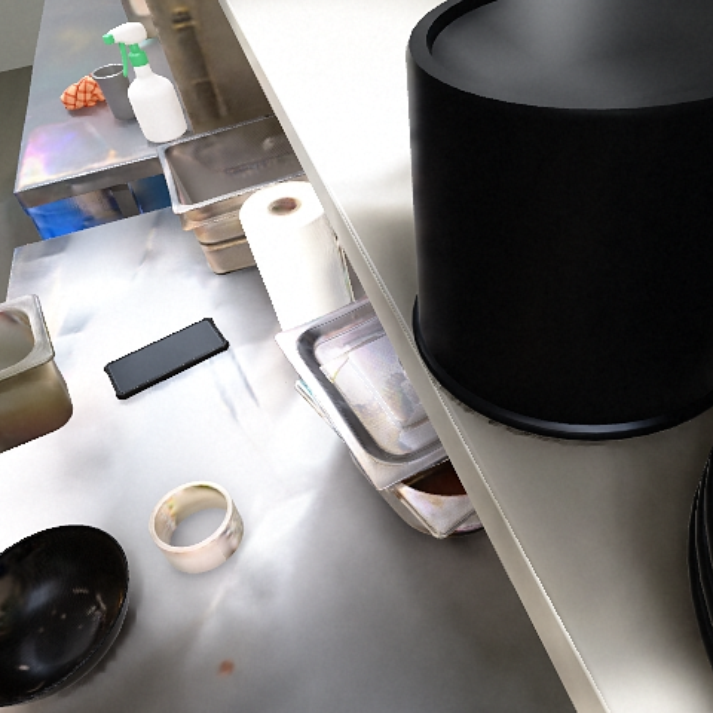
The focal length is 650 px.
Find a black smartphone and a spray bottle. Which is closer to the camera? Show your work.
Black smartphone: at (171, 349), depth ≈ 95.1 cm
Spray bottle: at (164, 112), depth ≈ 130.5 cm
Comparison: 95.1 < 130.5
Closer: black smartphone
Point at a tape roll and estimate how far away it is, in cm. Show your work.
Pixel: (214, 498)
Opposite edges: (176, 487), (216, 567)
Size in pixels = √((216 − 176)² + (567 − 487)²) = 89 px
True size ≈ 10.0 cm
Distance = focal length × true size ÷ size in pixels = 650 × 10.0 ÷ 89 = 73.0 cm
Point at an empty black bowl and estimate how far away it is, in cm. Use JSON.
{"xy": [34, 603], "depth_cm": 68.0}
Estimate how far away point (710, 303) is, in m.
0.148
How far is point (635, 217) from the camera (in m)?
0.128
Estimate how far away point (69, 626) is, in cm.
66.9
